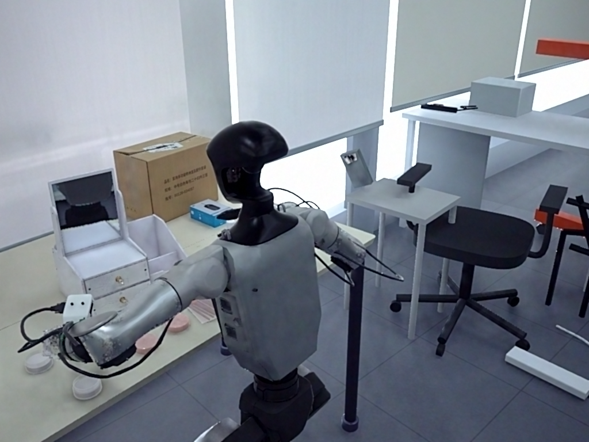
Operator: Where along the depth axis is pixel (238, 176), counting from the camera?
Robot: 1.02 meters
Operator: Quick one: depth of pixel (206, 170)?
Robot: 1.85 meters
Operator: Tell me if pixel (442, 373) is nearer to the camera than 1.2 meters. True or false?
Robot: false
